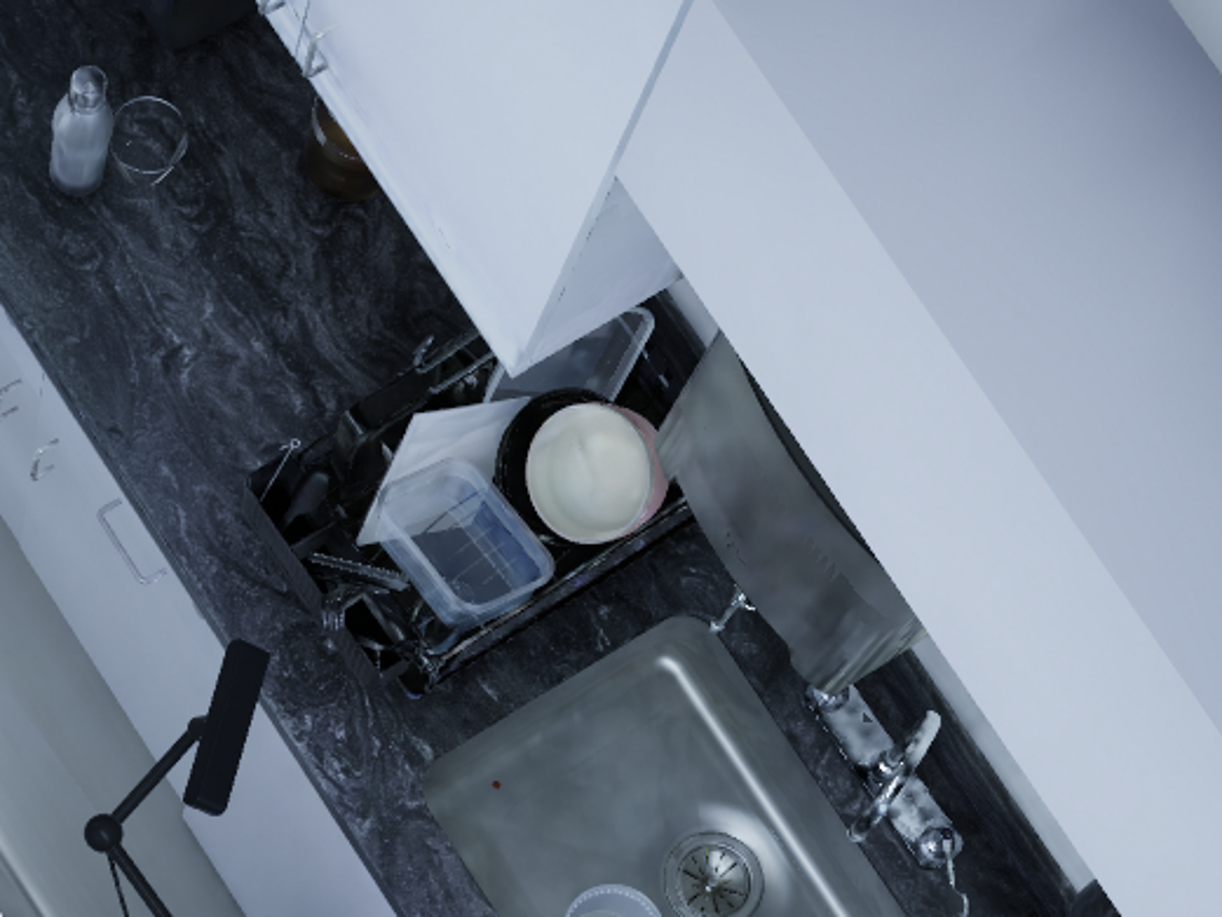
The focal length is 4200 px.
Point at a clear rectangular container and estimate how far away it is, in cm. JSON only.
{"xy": [435, 503], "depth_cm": 455.3}
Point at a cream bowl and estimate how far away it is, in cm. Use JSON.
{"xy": [592, 463], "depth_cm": 456.7}
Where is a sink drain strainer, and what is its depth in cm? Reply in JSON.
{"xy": [721, 868], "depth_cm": 476.5}
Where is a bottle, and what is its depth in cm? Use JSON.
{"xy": [78, 120], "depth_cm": 451.9}
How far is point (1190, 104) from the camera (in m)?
3.34
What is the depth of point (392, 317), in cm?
472.0
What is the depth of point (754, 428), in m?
4.04
